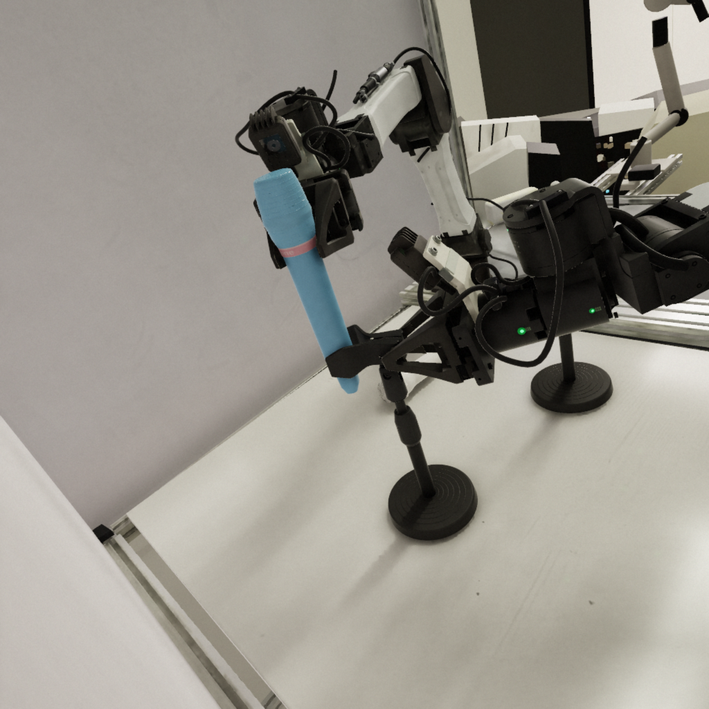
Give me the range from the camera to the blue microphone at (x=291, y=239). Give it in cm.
45.4 centimetres
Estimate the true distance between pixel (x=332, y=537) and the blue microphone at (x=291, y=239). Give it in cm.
38.2 centimetres
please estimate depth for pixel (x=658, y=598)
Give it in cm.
47.0 centimetres
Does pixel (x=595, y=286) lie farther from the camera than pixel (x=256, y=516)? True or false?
false
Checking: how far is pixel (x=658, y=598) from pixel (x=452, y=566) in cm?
19.4 centimetres
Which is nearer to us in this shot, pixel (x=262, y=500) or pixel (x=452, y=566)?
pixel (x=452, y=566)
